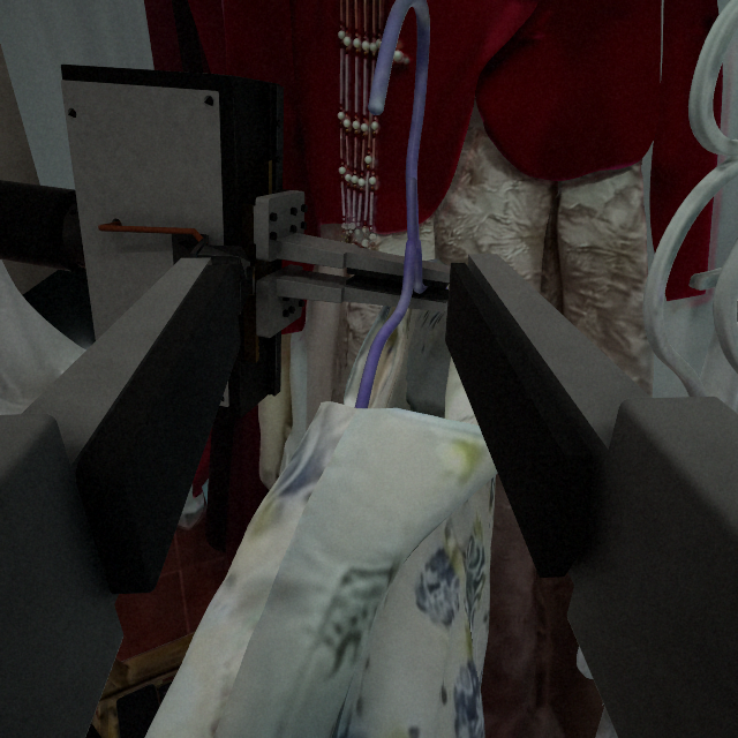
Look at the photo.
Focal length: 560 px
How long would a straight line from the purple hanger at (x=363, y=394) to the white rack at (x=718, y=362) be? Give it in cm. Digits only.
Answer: 35
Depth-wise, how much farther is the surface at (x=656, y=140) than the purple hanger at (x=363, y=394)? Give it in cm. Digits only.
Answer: 47
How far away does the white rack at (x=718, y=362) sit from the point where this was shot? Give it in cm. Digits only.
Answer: 41
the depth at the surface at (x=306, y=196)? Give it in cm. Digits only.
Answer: 62
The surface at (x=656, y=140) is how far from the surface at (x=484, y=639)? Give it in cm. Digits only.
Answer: 60
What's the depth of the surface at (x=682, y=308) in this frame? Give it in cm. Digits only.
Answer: 74
